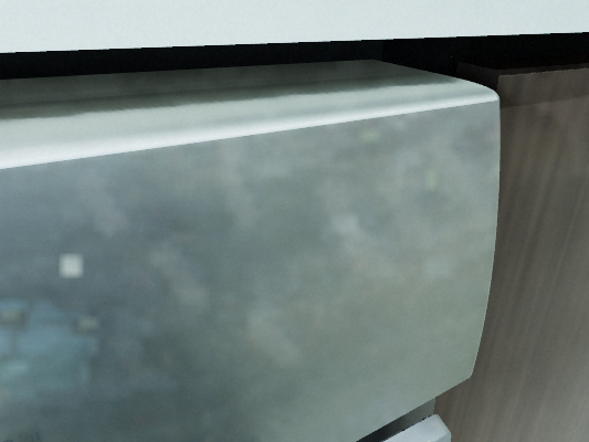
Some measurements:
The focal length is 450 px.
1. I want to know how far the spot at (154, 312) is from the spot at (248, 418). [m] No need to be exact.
0.04 m
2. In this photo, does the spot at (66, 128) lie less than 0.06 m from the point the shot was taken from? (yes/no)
No
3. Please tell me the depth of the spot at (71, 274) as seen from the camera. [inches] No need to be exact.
3 in
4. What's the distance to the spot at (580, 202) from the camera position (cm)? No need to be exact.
19 cm
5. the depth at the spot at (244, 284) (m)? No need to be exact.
0.09 m
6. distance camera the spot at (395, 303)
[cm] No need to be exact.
12 cm
